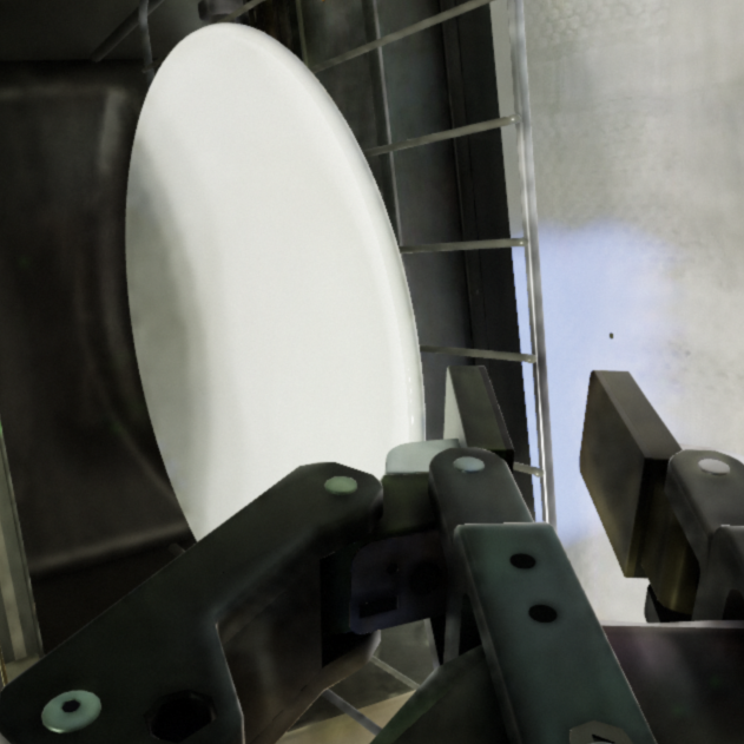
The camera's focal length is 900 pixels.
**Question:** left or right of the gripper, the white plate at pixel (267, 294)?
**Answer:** left

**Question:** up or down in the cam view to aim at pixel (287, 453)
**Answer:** down

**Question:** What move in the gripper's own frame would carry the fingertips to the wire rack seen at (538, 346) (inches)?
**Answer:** 0.1 inches to the right / 0.3 inches up / 0.7 inches forward

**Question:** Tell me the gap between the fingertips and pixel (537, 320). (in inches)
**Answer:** 0.9 inches

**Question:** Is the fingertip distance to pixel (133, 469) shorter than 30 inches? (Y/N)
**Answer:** Y

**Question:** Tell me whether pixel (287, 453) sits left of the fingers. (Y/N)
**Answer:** Y

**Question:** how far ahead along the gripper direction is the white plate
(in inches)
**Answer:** 3.9 inches

